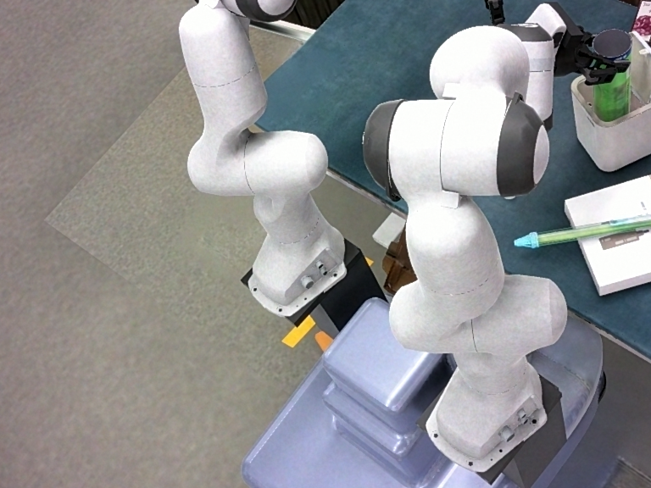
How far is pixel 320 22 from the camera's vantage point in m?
2.927

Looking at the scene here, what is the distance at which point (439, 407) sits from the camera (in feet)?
4.716

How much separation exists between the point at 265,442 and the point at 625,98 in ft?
3.600

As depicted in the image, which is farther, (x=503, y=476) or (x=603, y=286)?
(x=503, y=476)

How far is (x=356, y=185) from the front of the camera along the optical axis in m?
1.850

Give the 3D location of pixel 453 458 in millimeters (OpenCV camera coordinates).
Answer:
(224, 375, 1442)

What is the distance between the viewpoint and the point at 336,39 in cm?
206.4

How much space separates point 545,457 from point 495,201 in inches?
20.94

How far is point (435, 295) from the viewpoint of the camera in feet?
3.425

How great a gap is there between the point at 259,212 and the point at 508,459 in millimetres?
628

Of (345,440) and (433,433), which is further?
(345,440)

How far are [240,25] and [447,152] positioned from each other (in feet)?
1.716

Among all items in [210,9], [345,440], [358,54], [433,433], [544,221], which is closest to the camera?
[210,9]

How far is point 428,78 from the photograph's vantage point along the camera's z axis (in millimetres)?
1915

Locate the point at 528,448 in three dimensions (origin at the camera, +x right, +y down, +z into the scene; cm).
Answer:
(38.0, 38.3, 154.2)

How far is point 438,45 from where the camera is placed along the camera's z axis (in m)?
1.956

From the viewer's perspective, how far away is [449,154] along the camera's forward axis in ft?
3.033
